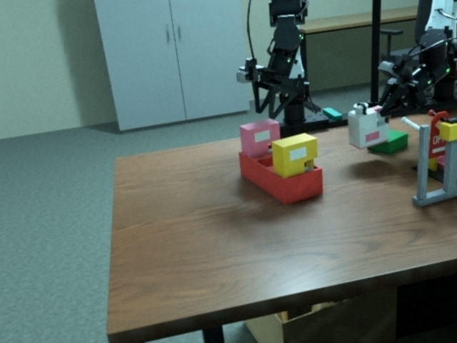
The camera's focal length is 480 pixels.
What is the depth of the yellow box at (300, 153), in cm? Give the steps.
Physical size ≈ 9.7 cm
Edge pixels: (272, 161), (316, 150)
Size in the image = √((316 - 272)² + (161 - 150)²) = 45 px
Depth = focal length · physical size / size in the image = 480 · 9.7 / 45 = 103.5 cm
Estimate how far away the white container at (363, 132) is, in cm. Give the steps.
Physical size ≈ 10.5 cm
Edge pixels: (366, 103), (369, 146)
Size in the image = √((369 - 366)² + (146 - 103)²) = 43 px
Depth = focal length · physical size / size in the image = 480 · 10.5 / 43 = 117.2 cm
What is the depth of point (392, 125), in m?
1.442
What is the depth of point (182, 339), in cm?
175.7
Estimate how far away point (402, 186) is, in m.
1.053
